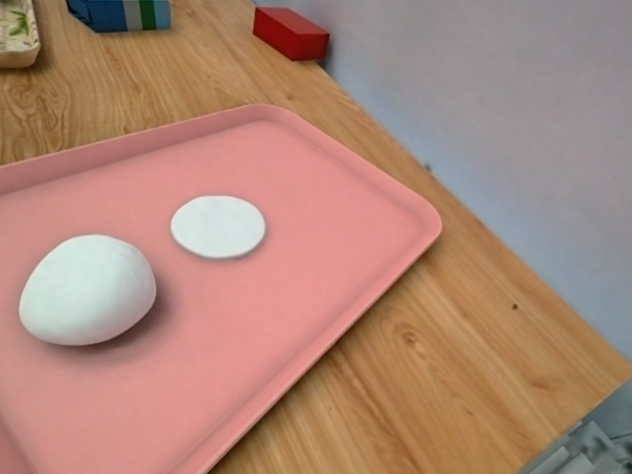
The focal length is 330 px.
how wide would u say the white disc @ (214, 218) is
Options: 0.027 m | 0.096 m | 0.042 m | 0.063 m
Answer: 0.063 m
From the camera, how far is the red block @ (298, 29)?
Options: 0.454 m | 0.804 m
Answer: 0.454 m
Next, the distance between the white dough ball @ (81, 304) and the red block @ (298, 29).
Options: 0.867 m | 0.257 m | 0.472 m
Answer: 0.472 m
